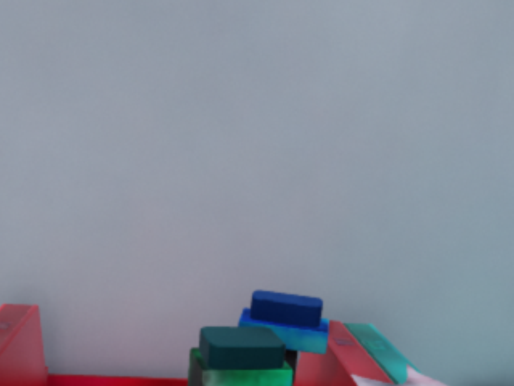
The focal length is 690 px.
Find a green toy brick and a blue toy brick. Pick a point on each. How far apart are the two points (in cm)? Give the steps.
Green toy brick: pixel (262, 378), depth: about 19.1 cm
Blue toy brick: pixel (310, 332), depth: about 21.1 cm
Offset across the image: about 1.8 cm
Depth offset = 21.1 - 19.1 = 2.0 cm
Distance = sqrt(offset across the image^2 + depth offset^2) = sqrt(1.8^2 + 2.0^2) = 2.7 cm
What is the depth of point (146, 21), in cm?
25.6
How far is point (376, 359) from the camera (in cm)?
22.3
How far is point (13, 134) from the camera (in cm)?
25.5
